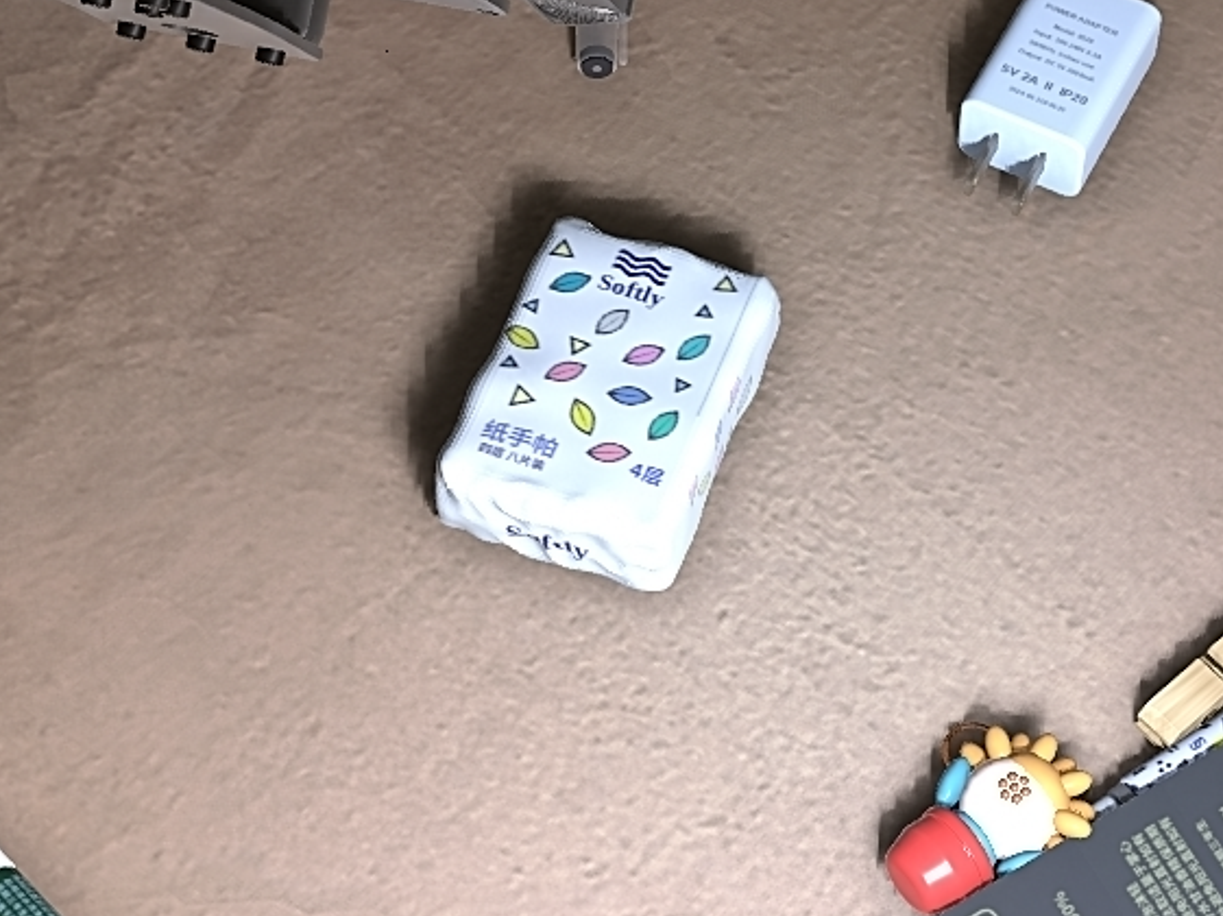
Prompt: Quick check: the white tissue pack near (583,411) wider than 30 mm?
Response: Yes.

Prompt: What is the length of the white tissue pack near (583,411) at its widest or tallest, whichever is longer?
Response: 81 mm.

Prompt: Quick check: how far is the white tissue pack near (583,411) from the wooden clothes peg near (1217,668)?
Response: 155 mm.

